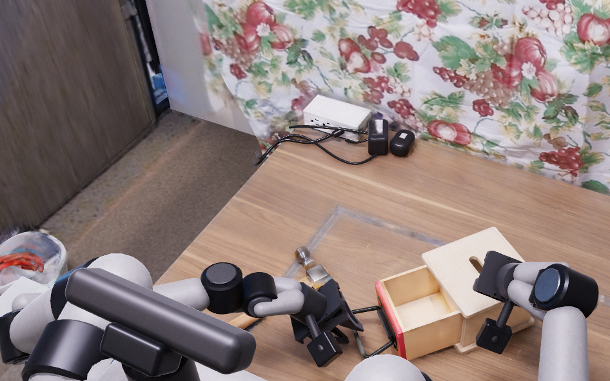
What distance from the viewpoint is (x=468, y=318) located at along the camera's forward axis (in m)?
1.237

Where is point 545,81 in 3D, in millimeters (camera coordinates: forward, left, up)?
(1433, -449, 203)

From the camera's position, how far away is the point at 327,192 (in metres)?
1.604

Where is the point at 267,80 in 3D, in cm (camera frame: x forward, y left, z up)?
(178.7, 8.7, 25.3)

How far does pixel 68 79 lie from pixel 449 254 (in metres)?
1.876

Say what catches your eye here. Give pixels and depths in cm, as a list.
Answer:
- hammer [320,274]: 141.3 cm
- drawer [423,317]: 134.0 cm
- black power adapter [378,131]: 165.8 cm

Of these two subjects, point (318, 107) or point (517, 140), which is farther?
point (318, 107)

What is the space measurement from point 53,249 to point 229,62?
1133mm

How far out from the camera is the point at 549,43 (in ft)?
4.576

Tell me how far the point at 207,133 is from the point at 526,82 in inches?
74.15

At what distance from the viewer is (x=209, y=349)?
604 millimetres

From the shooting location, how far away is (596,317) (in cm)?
132.9

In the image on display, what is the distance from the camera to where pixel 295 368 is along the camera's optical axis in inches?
51.09

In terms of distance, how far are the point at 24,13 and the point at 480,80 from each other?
1620 millimetres

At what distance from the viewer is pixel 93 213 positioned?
286.9 cm

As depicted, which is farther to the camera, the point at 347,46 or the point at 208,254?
the point at 347,46

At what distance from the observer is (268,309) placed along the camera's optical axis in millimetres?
1173

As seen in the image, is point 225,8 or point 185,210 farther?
point 185,210
